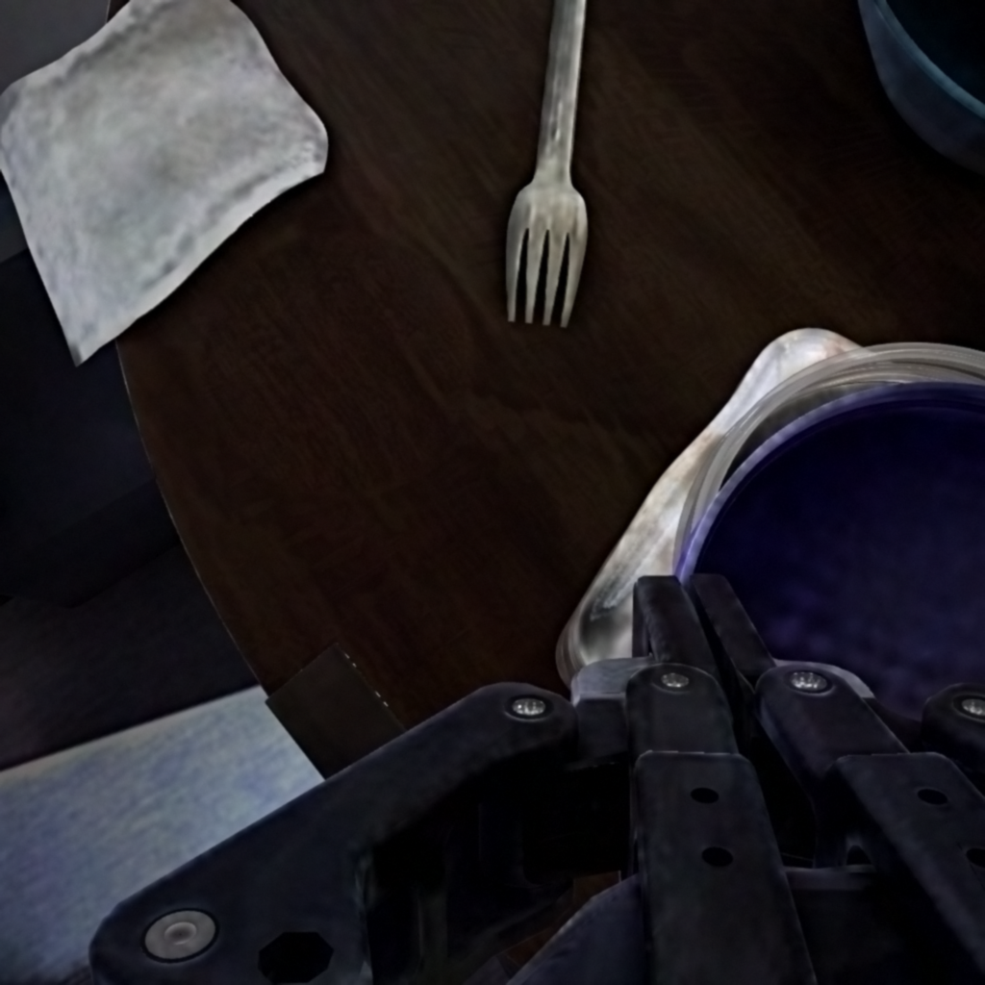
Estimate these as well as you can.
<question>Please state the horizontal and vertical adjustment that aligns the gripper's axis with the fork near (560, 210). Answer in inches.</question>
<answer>Left by 0.4 in, up by 2.4 in.</answer>
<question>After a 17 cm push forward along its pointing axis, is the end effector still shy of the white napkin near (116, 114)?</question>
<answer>Yes.</answer>
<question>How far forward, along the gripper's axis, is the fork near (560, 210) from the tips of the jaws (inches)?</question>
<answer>8.2 in.</answer>
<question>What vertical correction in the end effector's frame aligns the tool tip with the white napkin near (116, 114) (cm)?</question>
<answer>Up by 9.4 cm.</answer>
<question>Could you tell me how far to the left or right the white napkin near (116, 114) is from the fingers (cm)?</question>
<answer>Left by 17.0 cm.</answer>
